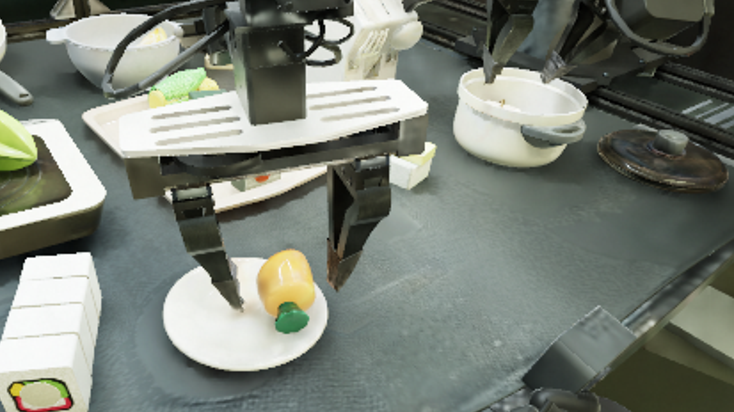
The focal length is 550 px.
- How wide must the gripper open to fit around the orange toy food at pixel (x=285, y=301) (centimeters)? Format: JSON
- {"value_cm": 3.4}
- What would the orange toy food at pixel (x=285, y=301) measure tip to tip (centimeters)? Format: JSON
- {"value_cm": 4.8}
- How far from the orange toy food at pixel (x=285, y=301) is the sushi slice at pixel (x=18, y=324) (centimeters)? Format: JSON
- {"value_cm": 14.2}
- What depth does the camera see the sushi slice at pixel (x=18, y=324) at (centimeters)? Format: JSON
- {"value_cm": 28.0}
